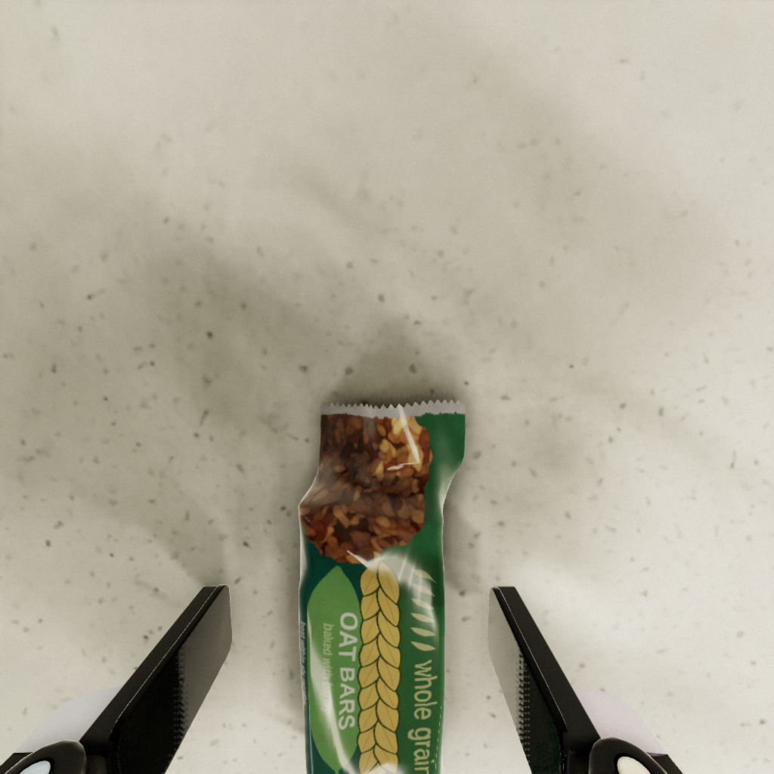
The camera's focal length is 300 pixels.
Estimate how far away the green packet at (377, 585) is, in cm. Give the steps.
Physical size: about 3.8 cm
Edges: (300, 581), (444, 590)
Size in pixels = sqrt((444 - 300)^2 + (590 - 581)^2) = 144 px
Depth = focal length * physical size / size in pixels = 300 * 3.8 / 144 = 7.9 cm
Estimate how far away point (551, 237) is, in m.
0.10
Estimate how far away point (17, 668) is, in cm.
10.3
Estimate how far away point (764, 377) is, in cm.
9.7
